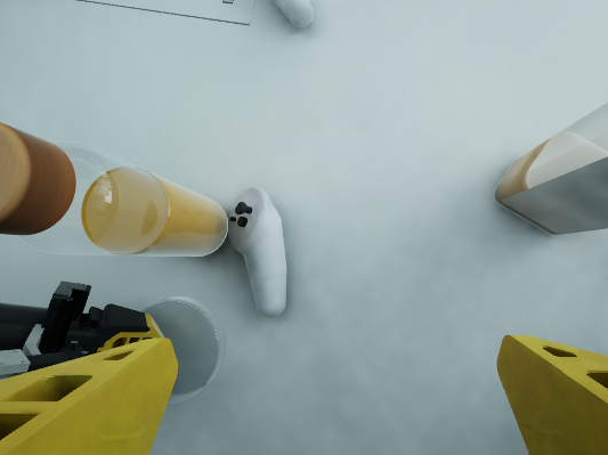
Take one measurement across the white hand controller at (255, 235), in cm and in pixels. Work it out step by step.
Physical size: about 13.1 cm
Opposite edges: (250, 187), (265, 316)
Size in the image = sqrt((265 - 250)^2 + (316 - 187)^2) = 130 px
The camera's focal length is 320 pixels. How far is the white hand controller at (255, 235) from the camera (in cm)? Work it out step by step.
Depth = focal length * physical size / size in the image = 320 * 13.1 / 130 = 32.2 cm
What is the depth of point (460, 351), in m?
0.33
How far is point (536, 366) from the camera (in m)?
0.08
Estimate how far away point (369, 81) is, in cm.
36.2
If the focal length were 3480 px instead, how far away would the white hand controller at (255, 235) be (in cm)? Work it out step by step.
Depth = focal length * physical size / size in the image = 3480 * 13.1 / 130 = 350.7 cm
